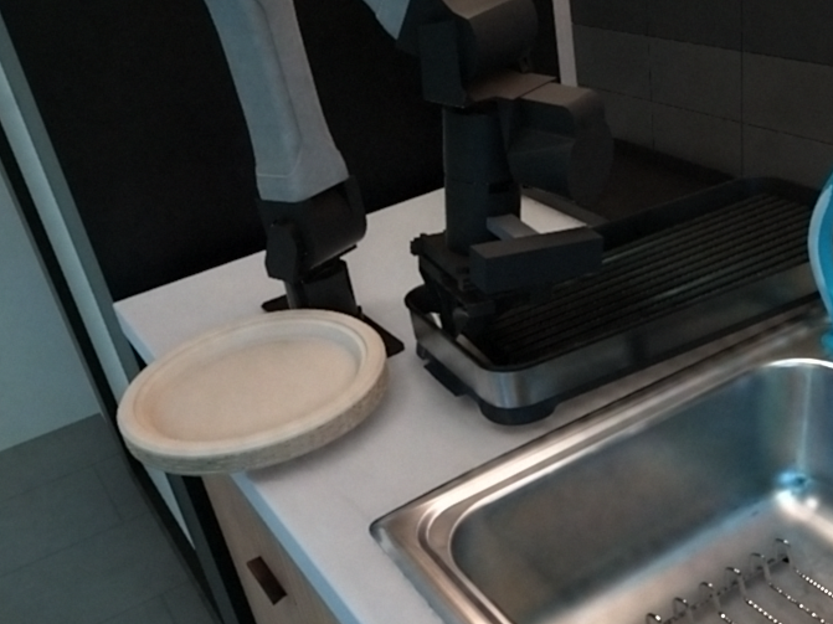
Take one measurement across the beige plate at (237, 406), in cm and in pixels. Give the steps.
Real span ≈ 22.0 cm
Edges: (119, 427), (382, 340)
Apparent span = √((382 − 119)² + (427 − 340)²) = 277 px
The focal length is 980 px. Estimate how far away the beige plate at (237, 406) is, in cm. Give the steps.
Distance from the camera = focal length × real span / apparent span = 980 × 22.0 / 277 = 77.8 cm
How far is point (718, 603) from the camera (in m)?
0.719
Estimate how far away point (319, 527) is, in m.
0.684
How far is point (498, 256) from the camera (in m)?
0.643
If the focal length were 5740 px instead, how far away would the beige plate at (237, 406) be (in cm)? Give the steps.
Distance from the camera = focal length × real span / apparent span = 5740 × 22.0 / 277 = 455.9 cm
